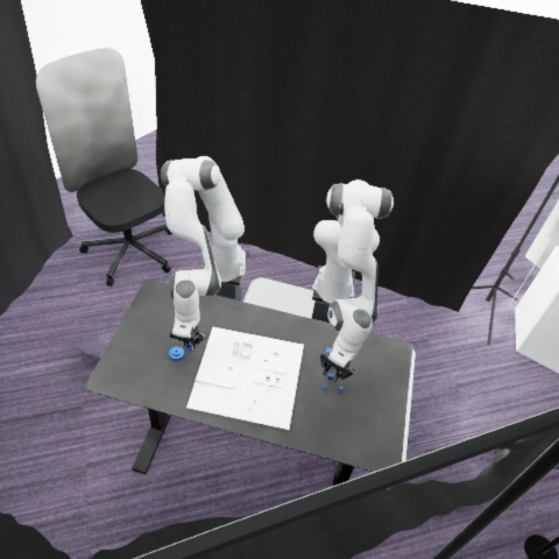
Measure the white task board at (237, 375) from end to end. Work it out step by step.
Real span ≈ 38.4 cm
Edge pixels: (199, 368), (296, 387)
Apparent span = √((296 - 199)² + (387 - 368)²) = 99 px
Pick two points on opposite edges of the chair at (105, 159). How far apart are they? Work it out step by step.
Real span ≈ 118.2 cm
Edge pixels: (77, 53), (128, 246)
Apparent span = √((128 - 77)² + (246 - 53)²) = 200 px
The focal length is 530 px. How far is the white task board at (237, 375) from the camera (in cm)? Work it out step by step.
Distance from the camera = focal length · real span / apparent span = 530 · 38.4 / 99 = 205.6 cm
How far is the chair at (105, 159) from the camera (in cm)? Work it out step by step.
Distance from the camera = focal length · real span / apparent span = 530 · 118.2 / 200 = 313.2 cm
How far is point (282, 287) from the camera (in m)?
3.07
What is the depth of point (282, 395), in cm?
199.1
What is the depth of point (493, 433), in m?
0.58
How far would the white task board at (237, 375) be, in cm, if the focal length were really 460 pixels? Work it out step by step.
Distance from the camera = focal length · real span / apparent span = 460 · 38.4 / 99 = 178.4 cm
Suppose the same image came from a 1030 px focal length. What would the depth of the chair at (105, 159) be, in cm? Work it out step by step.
Distance from the camera = focal length · real span / apparent span = 1030 · 118.2 / 200 = 608.7 cm
